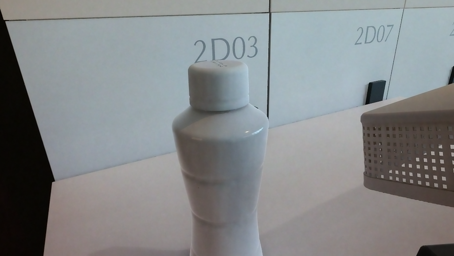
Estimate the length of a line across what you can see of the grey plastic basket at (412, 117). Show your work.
Actual size ≈ 5.9 cm
Opposite edges: (363, 145), (450, 145)
Size in the image = 450 − 363 = 87 px
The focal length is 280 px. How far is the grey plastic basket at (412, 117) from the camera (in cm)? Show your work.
Depth = focal length × actual size / size in the image = 280 × 5.9 / 87 = 19.0 cm
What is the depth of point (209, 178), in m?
0.17
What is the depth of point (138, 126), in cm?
43.7
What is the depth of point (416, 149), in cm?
18.7
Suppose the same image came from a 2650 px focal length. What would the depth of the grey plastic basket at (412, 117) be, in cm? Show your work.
Depth = focal length × actual size / size in the image = 2650 × 5.9 / 87 = 179.7 cm
